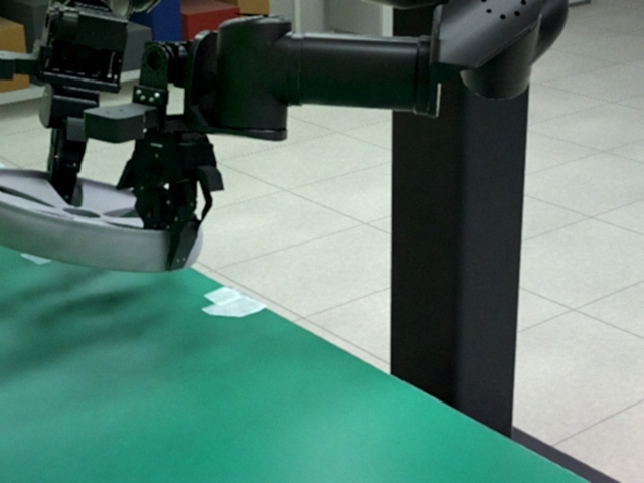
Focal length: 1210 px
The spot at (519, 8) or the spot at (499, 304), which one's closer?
Looking at the spot at (499, 304) and the spot at (519, 8), the camera sits closer to the spot at (519, 8).

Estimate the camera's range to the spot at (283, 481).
The camera is separated from the spot at (283, 481) by 3.6 feet.

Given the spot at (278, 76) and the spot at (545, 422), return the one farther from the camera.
Of the two, the spot at (278, 76) and the spot at (545, 422), the farther is the spot at (545, 422).

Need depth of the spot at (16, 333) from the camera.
Seen from the camera, the spot at (16, 333) lies at a depth of 4.5 feet.

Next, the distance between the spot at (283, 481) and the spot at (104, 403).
The real-world distance between the spot at (283, 481) and the spot at (104, 403) is approximately 0.8 feet.

